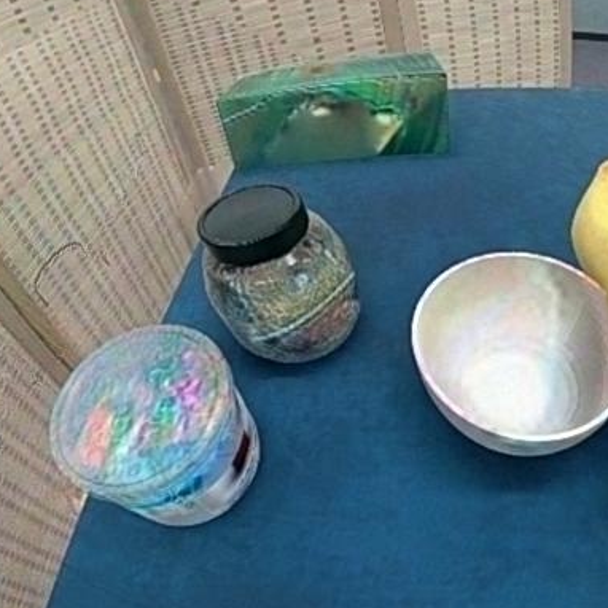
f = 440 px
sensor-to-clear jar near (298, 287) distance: 237 millimeters.
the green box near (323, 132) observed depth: 447 millimeters.
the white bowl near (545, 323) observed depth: 243 millimeters.
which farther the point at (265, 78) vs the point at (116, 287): The point at (116, 287).
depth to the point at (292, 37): 669 millimeters.
